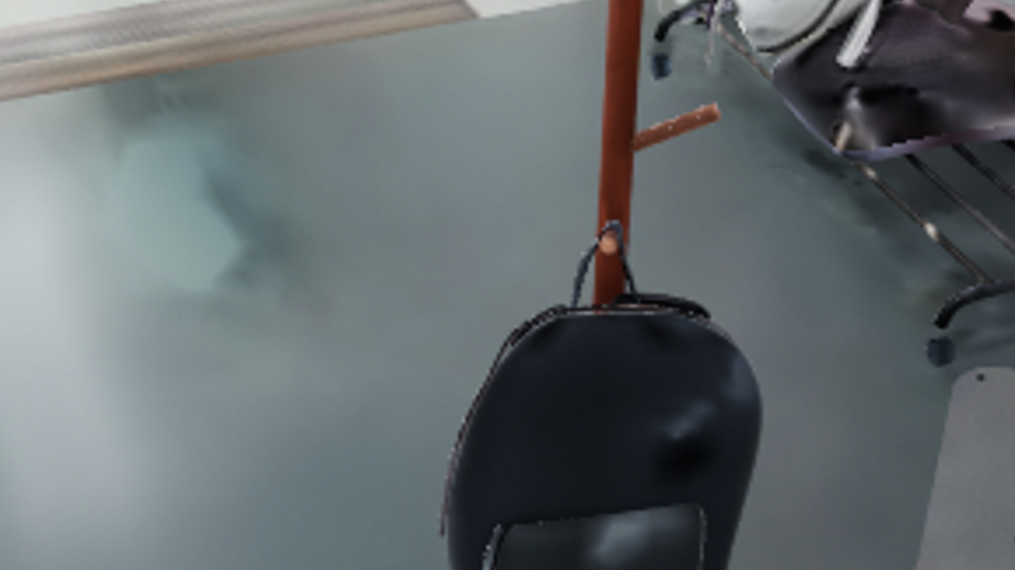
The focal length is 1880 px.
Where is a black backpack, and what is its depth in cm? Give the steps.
Pixel: (561, 442)
Edges: (462, 422), (748, 490)
Size in pixels = √((748 - 462)² + (490 - 422)²) = 294 px
True size ≈ 31.1 cm
Depth = focal length · true size / size in pixels = 1880 · 31.1 / 294 = 198.9 cm
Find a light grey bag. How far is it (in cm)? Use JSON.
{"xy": [768, 29], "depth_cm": 334.1}
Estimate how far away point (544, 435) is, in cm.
181.0
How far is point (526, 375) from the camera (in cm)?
178.0
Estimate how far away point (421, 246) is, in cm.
326.7
